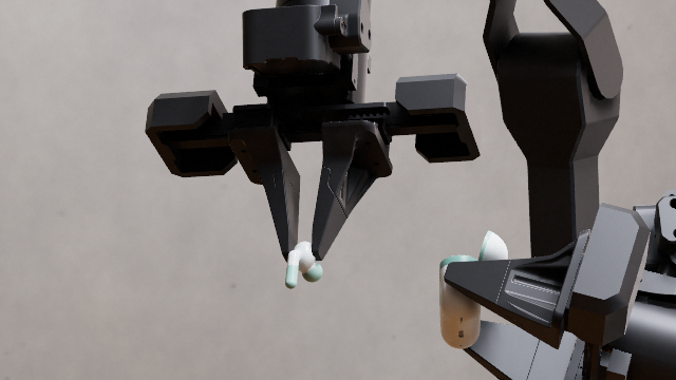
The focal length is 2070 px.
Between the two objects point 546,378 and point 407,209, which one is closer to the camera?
point 546,378

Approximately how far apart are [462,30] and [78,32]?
0.43 meters

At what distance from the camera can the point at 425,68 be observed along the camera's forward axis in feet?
6.63

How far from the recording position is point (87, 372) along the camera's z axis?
5.969ft

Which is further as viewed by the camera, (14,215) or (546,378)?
(14,215)

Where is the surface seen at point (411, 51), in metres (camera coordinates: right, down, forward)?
(0.071, -0.135, 2.009)

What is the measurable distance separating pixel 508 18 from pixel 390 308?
61.4 centimetres

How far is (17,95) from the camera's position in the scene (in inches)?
69.40

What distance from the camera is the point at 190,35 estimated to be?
186.0cm

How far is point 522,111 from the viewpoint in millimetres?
1434

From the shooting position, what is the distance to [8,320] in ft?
5.81

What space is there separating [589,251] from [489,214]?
3.477 ft

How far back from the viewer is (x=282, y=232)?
1.15 m

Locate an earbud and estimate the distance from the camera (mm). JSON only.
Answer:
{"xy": [296, 261], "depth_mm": 1142}

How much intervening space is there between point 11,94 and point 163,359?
0.28 meters

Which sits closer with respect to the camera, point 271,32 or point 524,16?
point 271,32

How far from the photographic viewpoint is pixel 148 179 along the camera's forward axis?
1.84 metres

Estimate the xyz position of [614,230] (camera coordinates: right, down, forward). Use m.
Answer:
(0.137, 0.020, 1.026)
